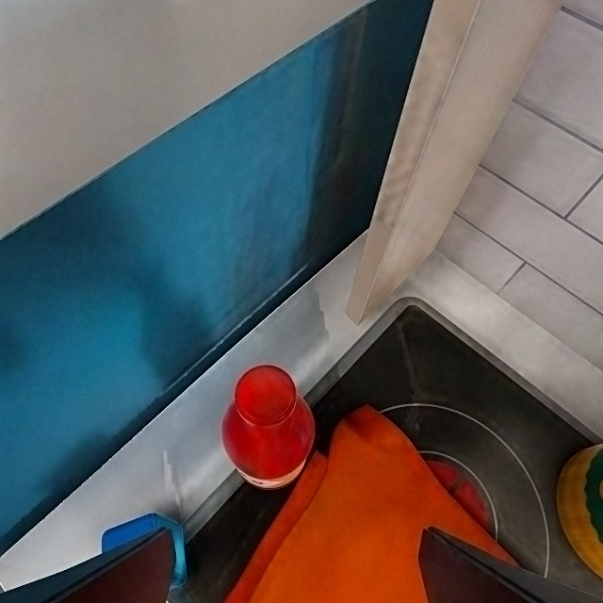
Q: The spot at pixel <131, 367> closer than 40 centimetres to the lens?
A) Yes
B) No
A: A)
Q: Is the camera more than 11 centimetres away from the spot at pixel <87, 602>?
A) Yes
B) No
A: B)
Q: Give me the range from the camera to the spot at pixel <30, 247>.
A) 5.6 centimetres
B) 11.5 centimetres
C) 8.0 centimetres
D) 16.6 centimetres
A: B)
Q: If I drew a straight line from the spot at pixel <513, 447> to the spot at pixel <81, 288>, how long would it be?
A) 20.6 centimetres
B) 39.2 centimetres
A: A)
